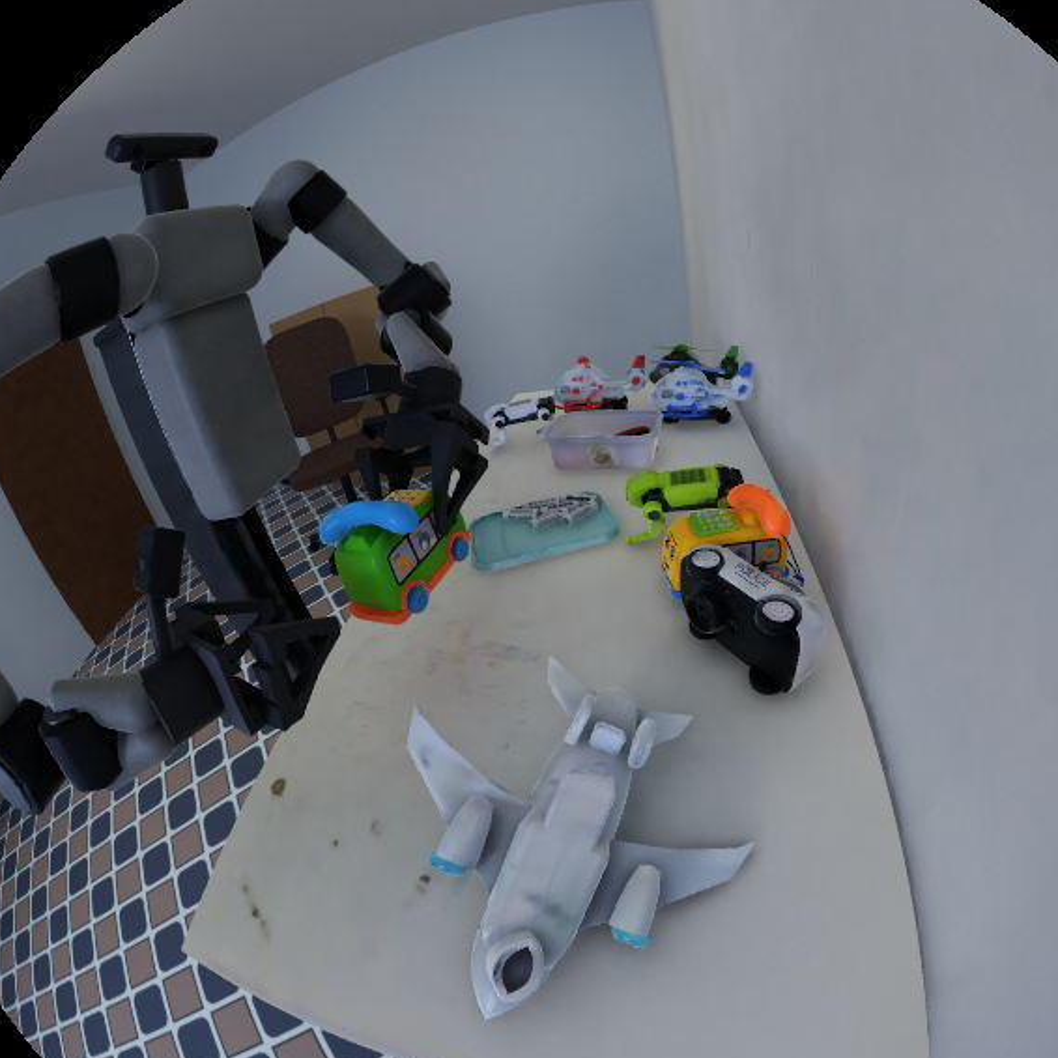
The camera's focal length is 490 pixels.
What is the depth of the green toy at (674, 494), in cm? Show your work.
Real size ≈ 11.9 cm
Opposite edges: (638, 508), (740, 470)
Apparent size = √((740 - 638)² + (508 - 470)²) = 109 px
Distance = focal length · real size / apparent size = 490 · 11.9 / 109 = 53.5 cm
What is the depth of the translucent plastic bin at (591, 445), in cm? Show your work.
Real size ≈ 17.1 cm
Opposite edges: (542, 439), (657, 439)
Apparent size = 657 - 542 = 115 px
Distance = focal length · real size / apparent size = 490 · 17.1 / 115 = 72.9 cm
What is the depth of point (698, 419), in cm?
83.1
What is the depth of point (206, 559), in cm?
62.6
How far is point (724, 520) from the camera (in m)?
0.438
